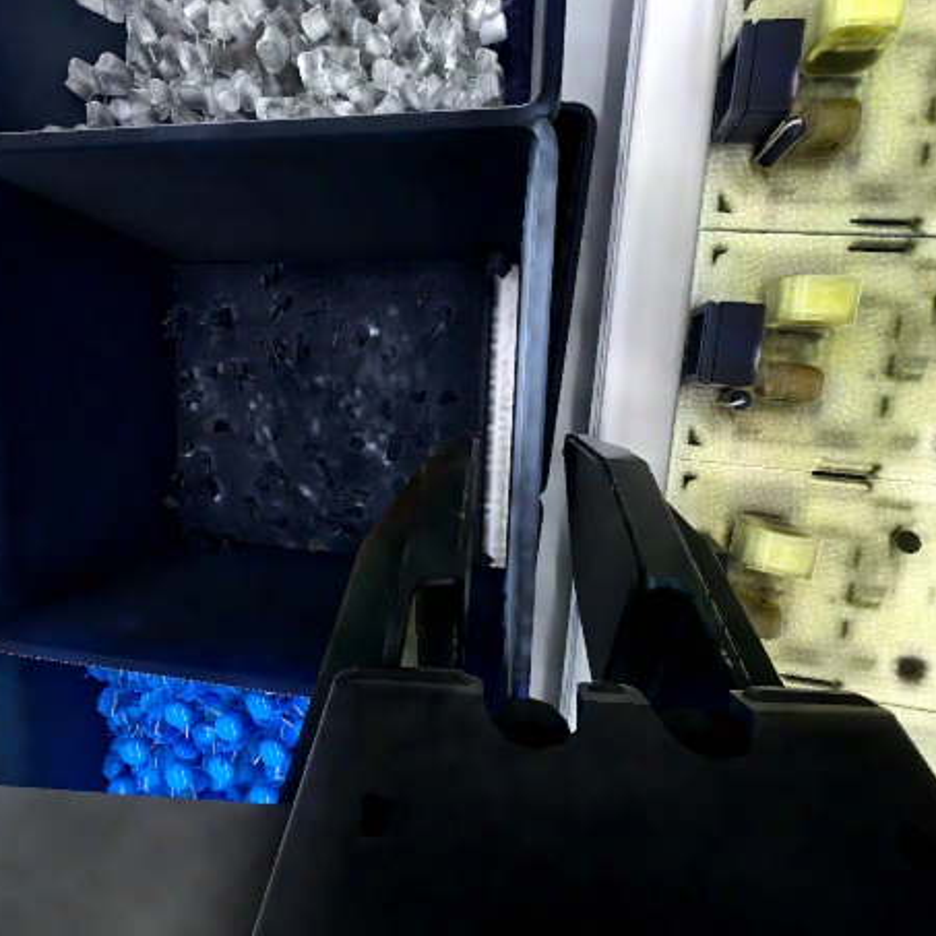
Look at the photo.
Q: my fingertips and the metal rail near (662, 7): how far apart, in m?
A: About 0.126 m.
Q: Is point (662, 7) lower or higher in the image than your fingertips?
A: Higher.
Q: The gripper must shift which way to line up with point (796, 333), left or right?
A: Right.
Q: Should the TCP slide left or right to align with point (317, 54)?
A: Left.
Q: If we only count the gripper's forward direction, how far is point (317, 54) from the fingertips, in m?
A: About 0.057 m.
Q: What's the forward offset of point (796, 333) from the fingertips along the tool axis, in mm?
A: About 38 mm.
